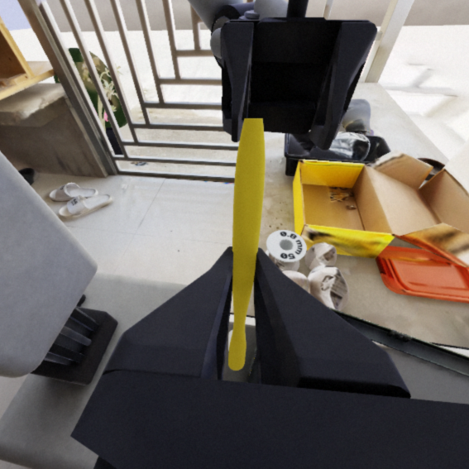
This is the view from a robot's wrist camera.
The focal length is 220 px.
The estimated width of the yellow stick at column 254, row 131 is 1 cm.
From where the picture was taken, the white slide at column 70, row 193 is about 130 cm away.
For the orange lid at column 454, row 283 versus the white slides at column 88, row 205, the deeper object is the white slides.
